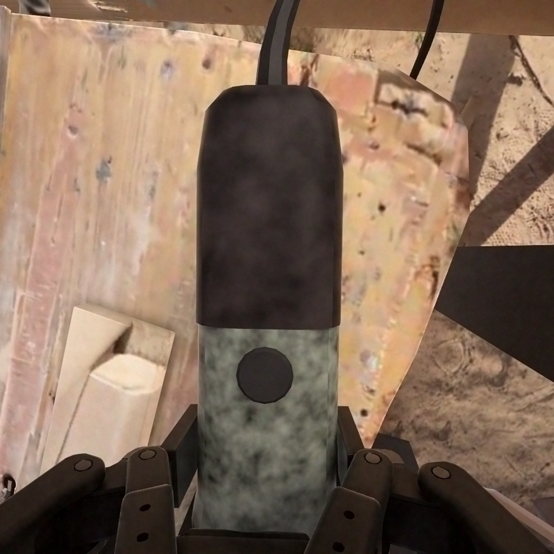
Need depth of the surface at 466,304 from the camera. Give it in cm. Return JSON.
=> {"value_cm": 52.8}
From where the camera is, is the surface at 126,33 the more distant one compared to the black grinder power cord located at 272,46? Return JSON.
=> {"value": true}
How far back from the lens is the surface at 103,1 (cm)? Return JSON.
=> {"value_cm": 71.2}
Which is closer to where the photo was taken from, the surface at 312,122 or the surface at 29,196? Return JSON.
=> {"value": "surface at 312,122"}
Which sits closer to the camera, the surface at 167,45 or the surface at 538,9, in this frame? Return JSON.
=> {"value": "surface at 167,45"}
